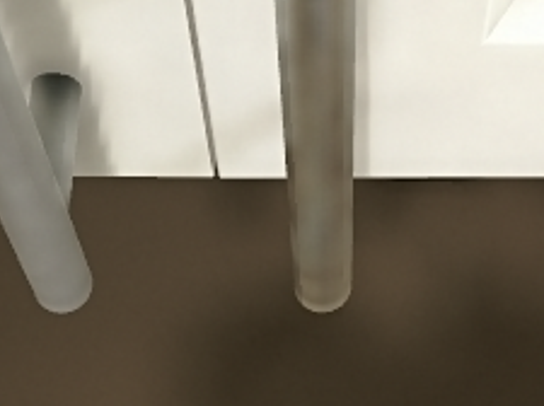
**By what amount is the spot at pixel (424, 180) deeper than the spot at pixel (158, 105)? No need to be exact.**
around 0.52 meters

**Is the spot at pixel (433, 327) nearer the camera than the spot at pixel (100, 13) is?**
no

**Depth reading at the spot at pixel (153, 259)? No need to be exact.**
around 0.81 meters

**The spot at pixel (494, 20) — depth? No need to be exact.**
around 0.27 meters

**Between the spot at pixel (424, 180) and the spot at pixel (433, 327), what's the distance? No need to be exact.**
around 0.09 meters

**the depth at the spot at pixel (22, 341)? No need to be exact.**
around 0.79 meters

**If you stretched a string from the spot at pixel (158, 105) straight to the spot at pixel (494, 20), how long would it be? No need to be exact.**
around 0.07 meters

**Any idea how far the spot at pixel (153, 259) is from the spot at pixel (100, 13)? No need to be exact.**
around 0.55 meters

